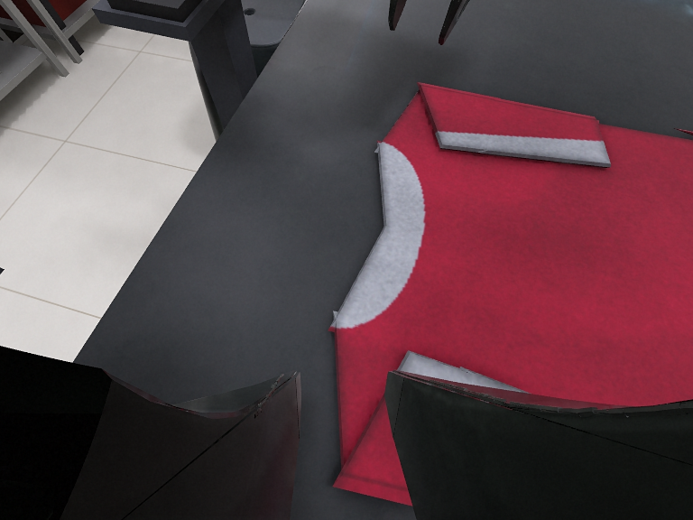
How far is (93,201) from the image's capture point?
3.328 feet

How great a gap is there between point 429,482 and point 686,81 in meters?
0.39

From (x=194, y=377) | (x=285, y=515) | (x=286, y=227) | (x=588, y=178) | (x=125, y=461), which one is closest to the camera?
(x=125, y=461)

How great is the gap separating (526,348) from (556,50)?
281mm

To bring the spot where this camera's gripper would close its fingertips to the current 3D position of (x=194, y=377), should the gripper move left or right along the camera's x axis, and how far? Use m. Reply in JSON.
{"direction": "left", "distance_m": 0.081}

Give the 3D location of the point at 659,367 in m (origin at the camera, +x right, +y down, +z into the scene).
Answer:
(0.161, 0.056, 0.171)

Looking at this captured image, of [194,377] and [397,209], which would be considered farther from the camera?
[397,209]

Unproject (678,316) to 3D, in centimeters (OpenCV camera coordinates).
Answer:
(18.2, 3.2, 18.4)

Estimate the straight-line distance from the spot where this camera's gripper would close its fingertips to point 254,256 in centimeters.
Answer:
11.2

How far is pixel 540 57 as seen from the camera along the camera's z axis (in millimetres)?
283

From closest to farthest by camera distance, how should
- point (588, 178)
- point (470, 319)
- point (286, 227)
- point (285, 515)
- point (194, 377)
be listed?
point (285, 515)
point (194, 377)
point (470, 319)
point (286, 227)
point (588, 178)

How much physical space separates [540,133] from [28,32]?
73.41 inches

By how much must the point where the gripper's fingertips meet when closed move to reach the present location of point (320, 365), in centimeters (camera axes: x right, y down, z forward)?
(-1.4, 2.4, 6.7)

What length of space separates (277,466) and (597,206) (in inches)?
9.74

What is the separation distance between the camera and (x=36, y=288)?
0.87 meters

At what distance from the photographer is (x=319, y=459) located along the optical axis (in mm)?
144

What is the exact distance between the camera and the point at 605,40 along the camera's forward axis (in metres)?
0.30

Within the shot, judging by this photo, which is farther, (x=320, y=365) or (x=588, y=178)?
(x=588, y=178)

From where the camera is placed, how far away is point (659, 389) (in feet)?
0.55

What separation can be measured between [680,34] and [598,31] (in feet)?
0.24

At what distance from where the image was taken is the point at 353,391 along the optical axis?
15.3 centimetres

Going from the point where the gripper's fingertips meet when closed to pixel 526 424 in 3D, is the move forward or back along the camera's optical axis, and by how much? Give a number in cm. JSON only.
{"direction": "back", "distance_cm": 5.8}

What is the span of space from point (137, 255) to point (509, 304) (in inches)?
43.70

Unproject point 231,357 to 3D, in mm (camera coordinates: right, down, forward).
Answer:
(-65, 54, 159)

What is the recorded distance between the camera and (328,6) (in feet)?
0.99

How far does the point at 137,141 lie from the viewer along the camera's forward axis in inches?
44.92
